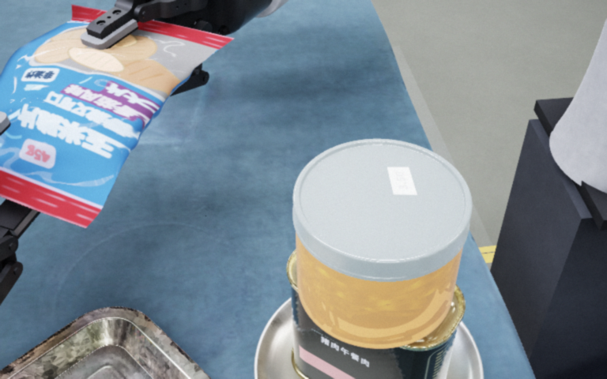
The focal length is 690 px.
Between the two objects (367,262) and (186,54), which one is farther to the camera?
(186,54)

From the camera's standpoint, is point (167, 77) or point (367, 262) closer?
point (367, 262)

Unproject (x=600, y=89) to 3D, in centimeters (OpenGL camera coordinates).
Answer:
(24.8, 8.4, -57.5)

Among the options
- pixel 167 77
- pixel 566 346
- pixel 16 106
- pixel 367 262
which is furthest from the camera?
pixel 566 346

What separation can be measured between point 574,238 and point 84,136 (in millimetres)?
427

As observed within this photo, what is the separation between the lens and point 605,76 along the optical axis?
566 mm

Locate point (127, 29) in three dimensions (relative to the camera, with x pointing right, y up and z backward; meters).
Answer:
(-0.126, 0.115, -0.494)

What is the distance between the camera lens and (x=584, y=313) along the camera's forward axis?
69.6 centimetres

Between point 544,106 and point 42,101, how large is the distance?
481mm

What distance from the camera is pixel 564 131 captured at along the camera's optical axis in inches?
24.81

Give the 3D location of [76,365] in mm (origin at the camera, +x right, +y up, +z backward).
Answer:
(-164, -127, -495)

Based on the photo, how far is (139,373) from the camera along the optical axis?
0.490 m

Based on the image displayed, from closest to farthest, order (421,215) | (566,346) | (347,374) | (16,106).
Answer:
(421,215) → (347,374) → (16,106) → (566,346)

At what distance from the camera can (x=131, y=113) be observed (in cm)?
45.2

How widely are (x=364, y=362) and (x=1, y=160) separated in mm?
258

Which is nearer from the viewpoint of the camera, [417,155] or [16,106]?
[417,155]

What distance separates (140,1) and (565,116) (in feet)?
1.289

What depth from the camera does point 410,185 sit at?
33.0 cm

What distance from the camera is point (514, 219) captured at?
0.762 m

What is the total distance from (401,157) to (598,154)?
322 mm

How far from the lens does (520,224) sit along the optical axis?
0.744 metres

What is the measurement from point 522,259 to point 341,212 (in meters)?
0.486

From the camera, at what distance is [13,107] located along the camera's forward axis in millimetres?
447
